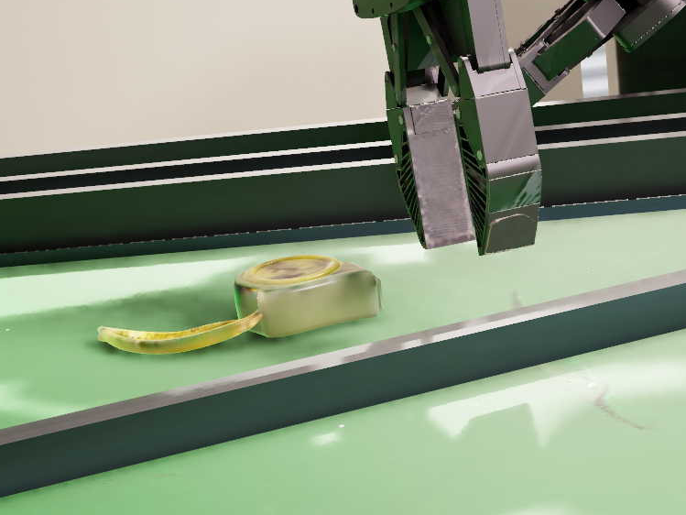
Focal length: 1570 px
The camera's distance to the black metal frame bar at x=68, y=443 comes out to 65 centimetres.
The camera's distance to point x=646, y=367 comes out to 70 centimetres.
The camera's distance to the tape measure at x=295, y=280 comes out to 80 centimetres.
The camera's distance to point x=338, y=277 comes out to 81 centimetres.
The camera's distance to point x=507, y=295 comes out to 83 centimetres.
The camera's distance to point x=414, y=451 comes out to 64 centimetres.
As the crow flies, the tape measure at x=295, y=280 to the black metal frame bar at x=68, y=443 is 19 centimetres.
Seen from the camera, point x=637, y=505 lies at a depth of 57 centimetres.
